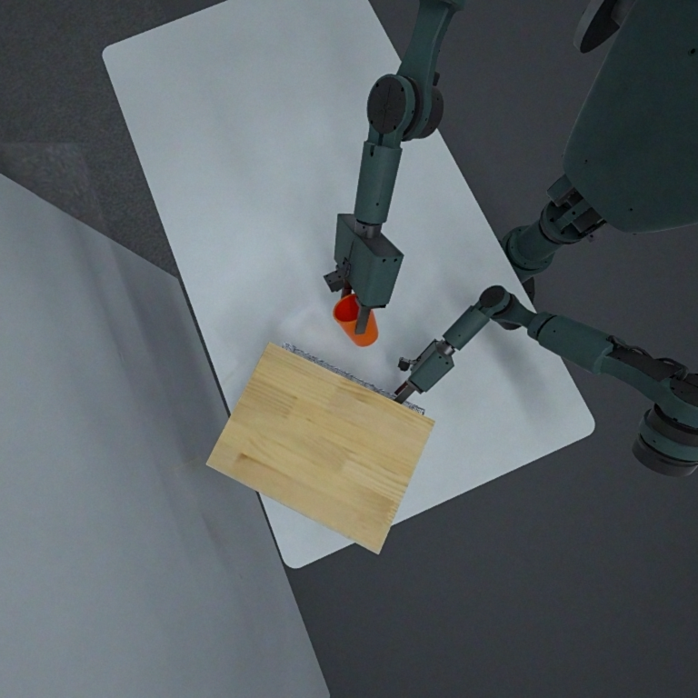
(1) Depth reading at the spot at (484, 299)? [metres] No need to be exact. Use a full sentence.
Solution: Judging by eye, the spot at (484, 299) is 0.53 m from the camera.
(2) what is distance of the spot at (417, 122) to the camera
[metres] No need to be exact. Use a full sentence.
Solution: The spot at (417, 122) has a depth from the camera of 0.31 m.
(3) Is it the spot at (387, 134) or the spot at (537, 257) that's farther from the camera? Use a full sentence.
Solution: Checking the spot at (387, 134) against the spot at (537, 257), the farther from the camera turns out to be the spot at (537, 257).
